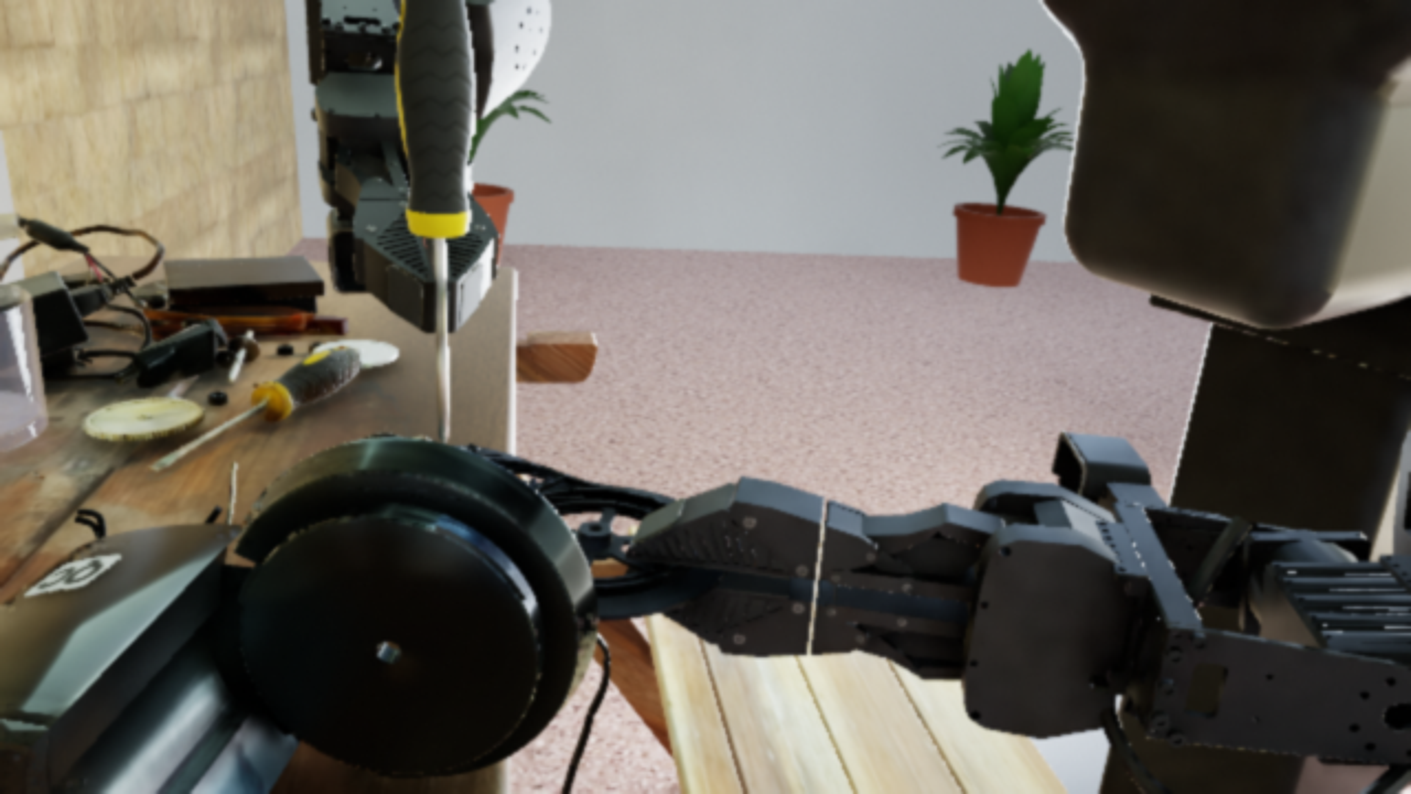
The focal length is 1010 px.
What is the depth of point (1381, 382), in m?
0.663
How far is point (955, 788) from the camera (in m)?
0.883
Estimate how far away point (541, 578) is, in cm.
33.4
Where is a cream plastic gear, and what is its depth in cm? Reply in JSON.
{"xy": [128, 424], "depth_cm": 63.5}
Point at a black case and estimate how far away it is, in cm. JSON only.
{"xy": [214, 290], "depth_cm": 83.7}
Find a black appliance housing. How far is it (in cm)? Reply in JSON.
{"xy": [95, 698], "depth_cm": 27.2}
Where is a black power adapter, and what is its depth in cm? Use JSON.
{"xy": [62, 320], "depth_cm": 70.1}
